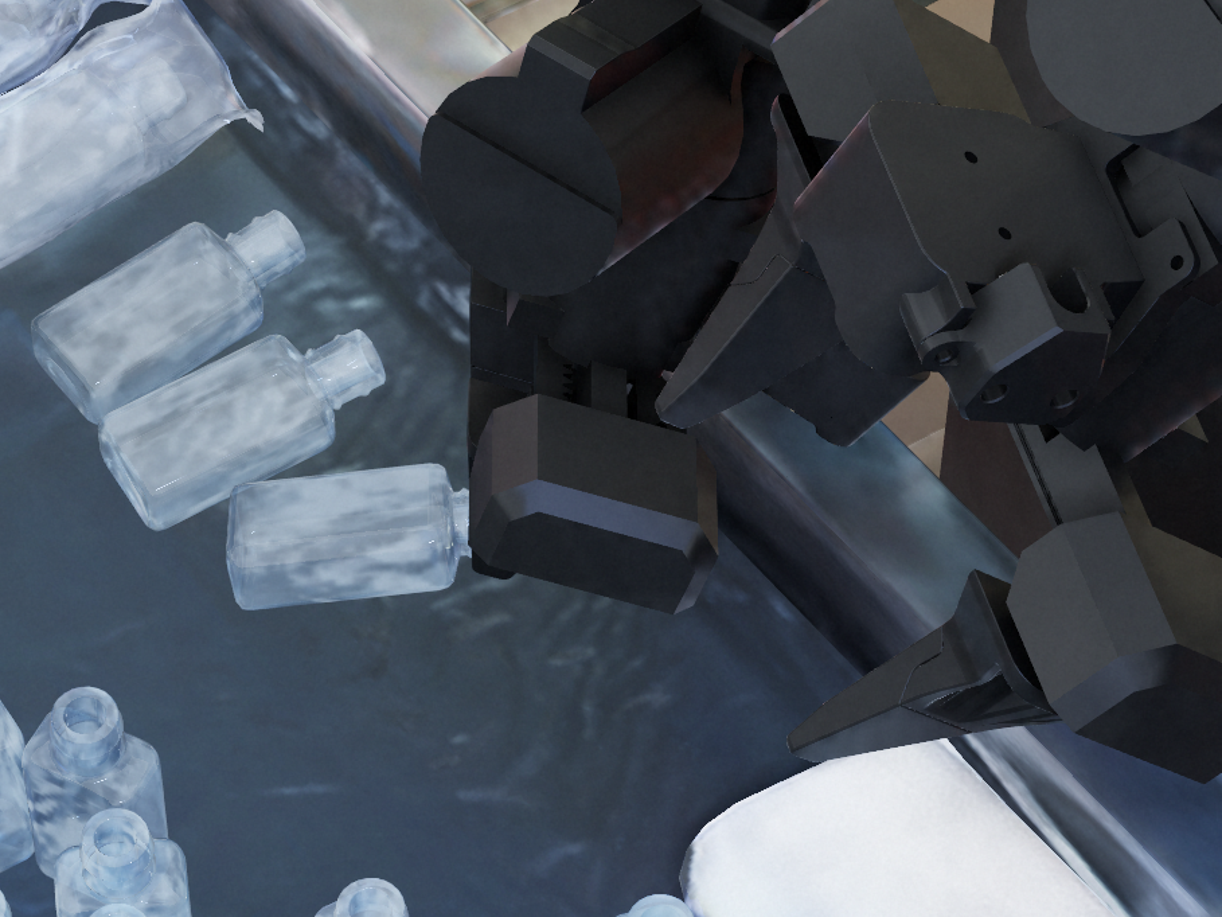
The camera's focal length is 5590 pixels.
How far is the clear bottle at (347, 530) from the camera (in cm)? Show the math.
Real size ≈ 3.6 cm
Endpoints: (341, 472), (355, 599)
Size in the image = √((355 - 341)² + (599 - 472)²) = 128 px
Depth = focal length × real size / size in the image = 5590 × 3.6 / 128 = 157.2 cm
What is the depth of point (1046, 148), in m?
1.159
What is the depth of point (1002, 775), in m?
1.532
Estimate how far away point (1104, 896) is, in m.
1.521
